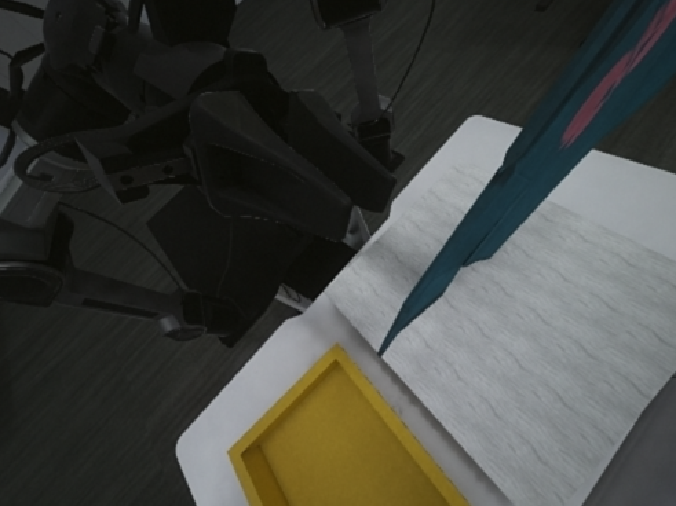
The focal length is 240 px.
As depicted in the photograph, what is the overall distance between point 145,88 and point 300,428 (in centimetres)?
59.6

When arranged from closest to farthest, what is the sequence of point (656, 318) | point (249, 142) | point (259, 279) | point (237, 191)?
point (249, 142), point (237, 191), point (656, 318), point (259, 279)

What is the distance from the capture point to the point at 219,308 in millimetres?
578

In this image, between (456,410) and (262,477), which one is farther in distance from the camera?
(262,477)

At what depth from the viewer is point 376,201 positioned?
0.425ft

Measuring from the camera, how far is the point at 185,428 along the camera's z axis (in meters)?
1.36

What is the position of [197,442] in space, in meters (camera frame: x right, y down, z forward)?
(-0.329, 0.444, 0.568)

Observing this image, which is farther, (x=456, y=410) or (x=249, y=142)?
(x=456, y=410)

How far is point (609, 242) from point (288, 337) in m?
0.66

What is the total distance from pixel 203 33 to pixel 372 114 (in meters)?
0.48

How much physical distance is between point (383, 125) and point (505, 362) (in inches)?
20.93

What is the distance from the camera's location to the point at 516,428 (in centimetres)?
33.7

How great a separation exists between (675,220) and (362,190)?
0.73 meters

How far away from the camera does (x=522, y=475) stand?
1.039ft

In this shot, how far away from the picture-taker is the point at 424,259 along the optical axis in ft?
1.56

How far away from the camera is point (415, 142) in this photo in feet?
5.57

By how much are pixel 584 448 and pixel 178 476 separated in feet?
5.78

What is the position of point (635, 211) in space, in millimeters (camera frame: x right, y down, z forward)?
(620, -88, 491)

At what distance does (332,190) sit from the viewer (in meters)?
0.10

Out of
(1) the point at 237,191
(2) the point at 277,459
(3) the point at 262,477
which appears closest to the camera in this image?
(1) the point at 237,191

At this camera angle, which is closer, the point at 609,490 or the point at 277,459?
the point at 609,490

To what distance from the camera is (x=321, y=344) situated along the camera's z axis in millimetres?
574

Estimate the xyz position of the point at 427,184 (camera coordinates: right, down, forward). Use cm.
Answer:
(24.8, -18.8, 66.3)
